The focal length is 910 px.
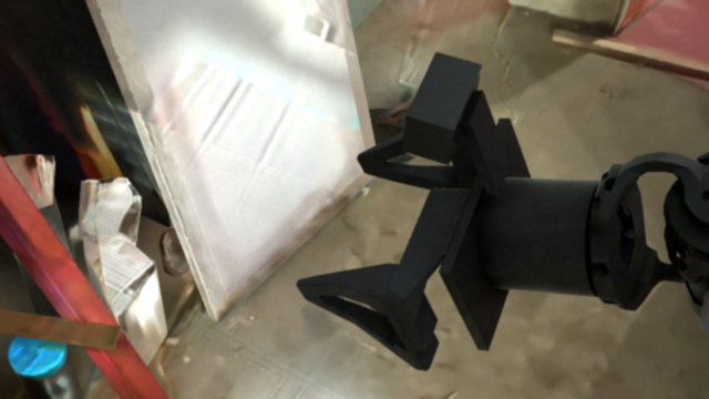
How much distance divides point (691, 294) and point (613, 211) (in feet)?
0.196

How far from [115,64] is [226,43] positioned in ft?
0.656

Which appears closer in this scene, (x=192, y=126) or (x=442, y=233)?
(x=442, y=233)

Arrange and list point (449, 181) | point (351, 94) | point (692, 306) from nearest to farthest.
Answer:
point (692, 306) → point (449, 181) → point (351, 94)

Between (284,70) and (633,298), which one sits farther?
(284,70)

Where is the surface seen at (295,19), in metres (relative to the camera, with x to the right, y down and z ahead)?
(-0.099, -0.300, 1.509)

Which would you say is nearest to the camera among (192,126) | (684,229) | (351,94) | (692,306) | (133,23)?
(684,229)

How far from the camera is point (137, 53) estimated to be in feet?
4.179

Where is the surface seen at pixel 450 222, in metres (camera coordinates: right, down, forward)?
(0.047, 0.011, 0.441)

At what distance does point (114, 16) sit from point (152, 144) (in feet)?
0.667

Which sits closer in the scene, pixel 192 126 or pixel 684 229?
pixel 684 229

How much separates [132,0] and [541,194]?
0.939m

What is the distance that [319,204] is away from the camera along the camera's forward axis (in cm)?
169.8

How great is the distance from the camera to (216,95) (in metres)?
1.415

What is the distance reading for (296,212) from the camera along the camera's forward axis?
1649 millimetres

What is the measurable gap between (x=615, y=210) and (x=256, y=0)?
3.633ft

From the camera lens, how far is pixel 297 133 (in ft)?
5.224

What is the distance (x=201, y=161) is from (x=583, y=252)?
1072mm

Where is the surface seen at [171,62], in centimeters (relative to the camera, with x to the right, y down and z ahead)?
(-26.8, -20.0, 132.5)

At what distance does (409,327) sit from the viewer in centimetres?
43.6

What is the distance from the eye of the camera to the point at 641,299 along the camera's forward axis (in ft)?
1.465

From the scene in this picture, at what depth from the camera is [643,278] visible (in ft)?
1.467

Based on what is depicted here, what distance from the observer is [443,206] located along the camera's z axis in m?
0.449
